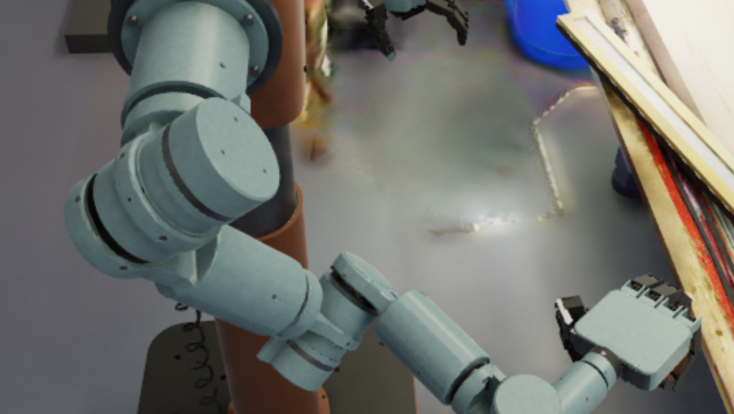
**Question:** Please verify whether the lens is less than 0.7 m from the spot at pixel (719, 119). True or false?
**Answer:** False

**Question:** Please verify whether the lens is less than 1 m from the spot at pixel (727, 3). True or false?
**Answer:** False

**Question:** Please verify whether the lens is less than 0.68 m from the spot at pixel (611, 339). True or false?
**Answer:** False

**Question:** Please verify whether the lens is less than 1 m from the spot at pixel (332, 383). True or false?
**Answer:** False

